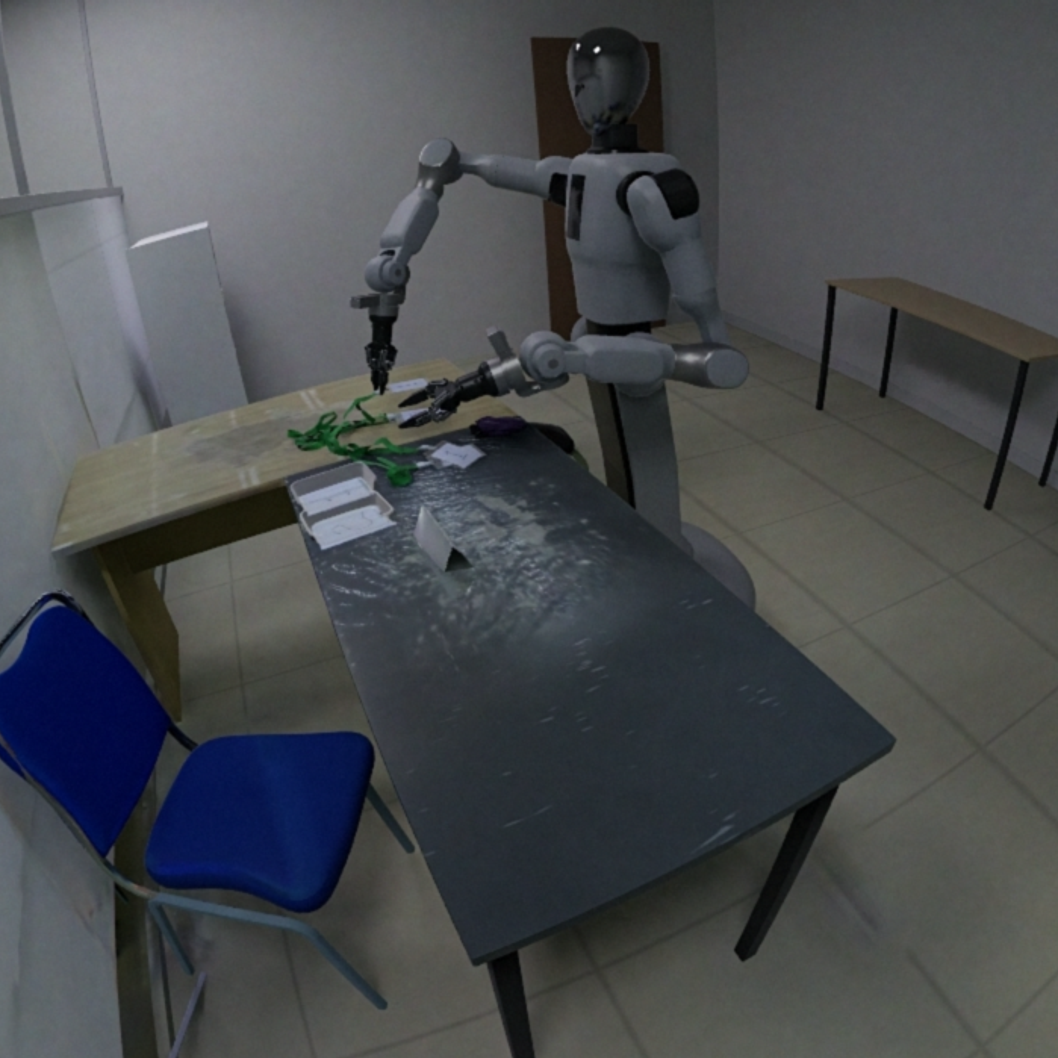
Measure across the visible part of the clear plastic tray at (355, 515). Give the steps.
Physical size ≈ 17.2 cm
Edge pixels: (307, 531), (390, 504)
Apparent size = √((390 - 307)² + (531 - 504)²) = 87 px
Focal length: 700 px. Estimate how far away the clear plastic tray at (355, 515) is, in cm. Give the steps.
Distance = focal length · physical size / apparent size = 700 · 17.2 / 87 = 138.4 cm
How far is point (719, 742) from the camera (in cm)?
83.5
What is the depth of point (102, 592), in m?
1.740
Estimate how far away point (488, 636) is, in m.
1.040
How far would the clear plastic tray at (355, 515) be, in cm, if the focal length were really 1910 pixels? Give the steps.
Distance = focal length · physical size / apparent size = 1910 · 17.2 / 87 = 377.6 cm
